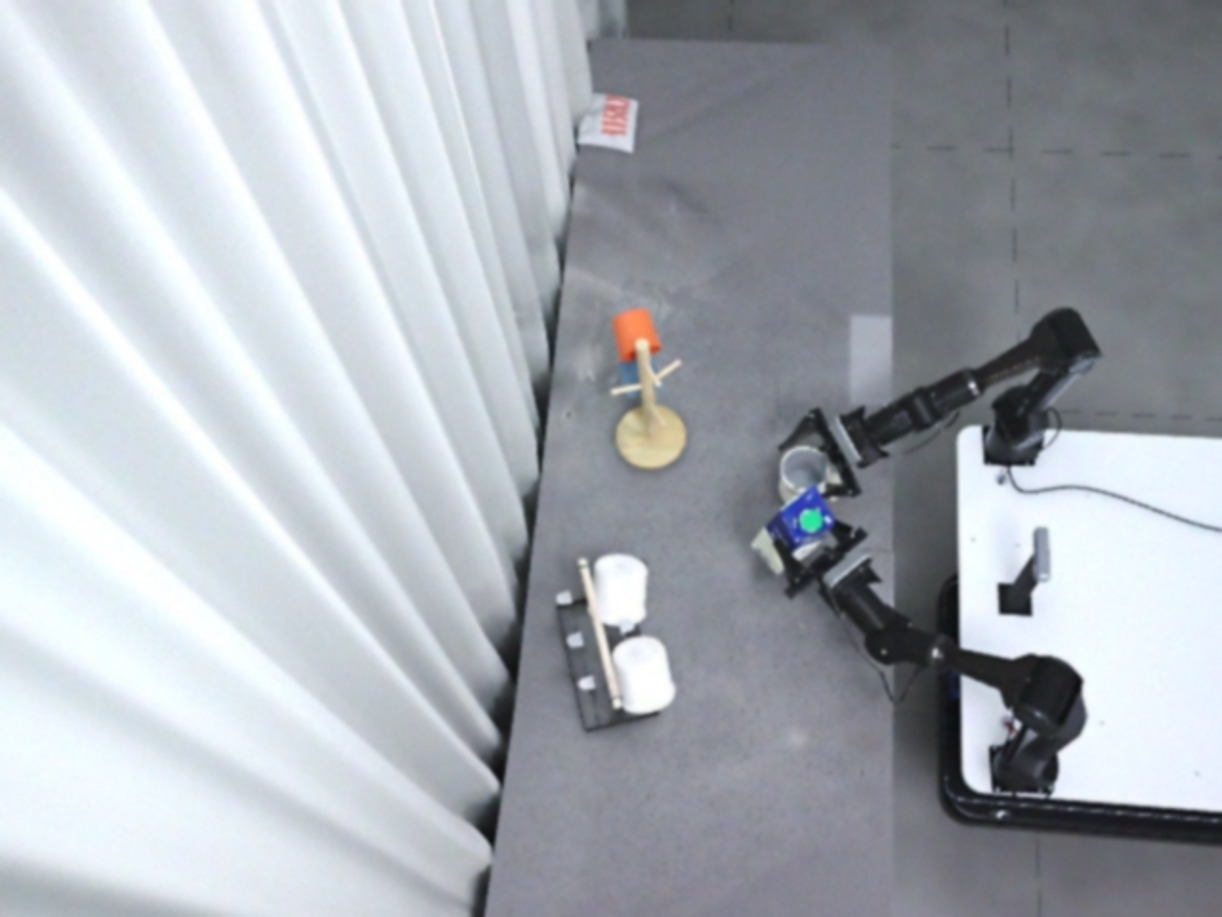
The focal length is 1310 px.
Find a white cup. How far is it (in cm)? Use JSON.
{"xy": [650, 692], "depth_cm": 207.6}
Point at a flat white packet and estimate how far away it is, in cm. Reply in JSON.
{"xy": [608, 115], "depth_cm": 268.1}
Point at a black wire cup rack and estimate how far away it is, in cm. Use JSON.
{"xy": [587, 581], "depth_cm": 211.1}
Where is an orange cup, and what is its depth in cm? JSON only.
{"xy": [638, 327], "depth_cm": 215.1}
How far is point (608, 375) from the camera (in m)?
2.464
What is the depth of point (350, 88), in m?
1.245
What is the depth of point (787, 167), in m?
2.630
